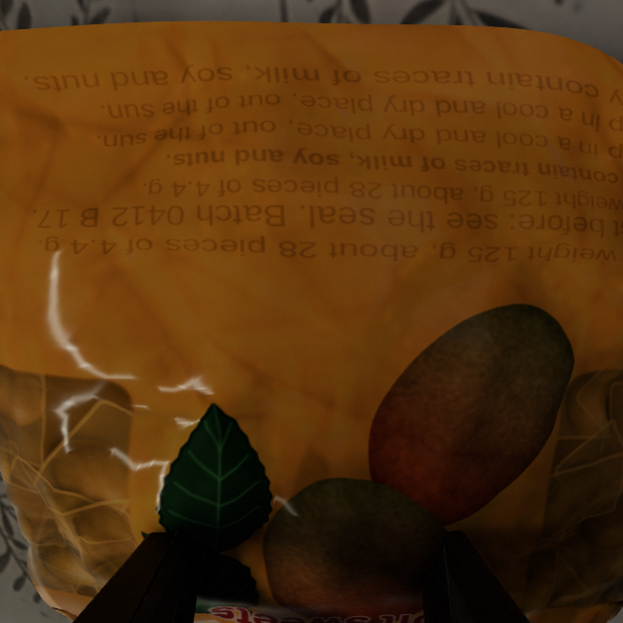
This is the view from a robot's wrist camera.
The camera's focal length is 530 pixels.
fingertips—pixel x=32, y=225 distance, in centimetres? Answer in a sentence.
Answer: The gap from the gripper tips to pixel x=32, y=225 is around 7.3 centimeters.
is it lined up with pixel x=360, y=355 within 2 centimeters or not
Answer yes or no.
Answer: no
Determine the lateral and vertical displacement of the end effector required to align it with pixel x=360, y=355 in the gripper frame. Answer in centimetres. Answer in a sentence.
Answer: In the end effector's frame, pointing the fingers straight at pixel x=360, y=355 calls for a shift of 0.7 centimeters to the right and 4.0 centimeters up.
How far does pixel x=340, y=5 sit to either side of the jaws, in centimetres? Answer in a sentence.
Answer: The lateral shift required before the jaws line up with pixel x=340, y=5 is 0.4 centimeters to the right.
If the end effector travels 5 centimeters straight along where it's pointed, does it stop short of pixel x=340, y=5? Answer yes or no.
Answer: yes
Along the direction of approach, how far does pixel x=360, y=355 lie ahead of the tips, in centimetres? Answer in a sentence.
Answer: Only counting the approach direction, pixel x=360, y=355 is forward of the fingertip plane by 0.5 centimeters.
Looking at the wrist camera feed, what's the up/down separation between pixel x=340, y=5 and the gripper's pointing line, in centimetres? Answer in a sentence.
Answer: In the gripper's frame, pixel x=340, y=5's up/down displacement from the approach line is 8.6 centimeters up.
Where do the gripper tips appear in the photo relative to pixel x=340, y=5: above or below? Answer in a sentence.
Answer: The gripper tips appear below pixel x=340, y=5 in the photo.
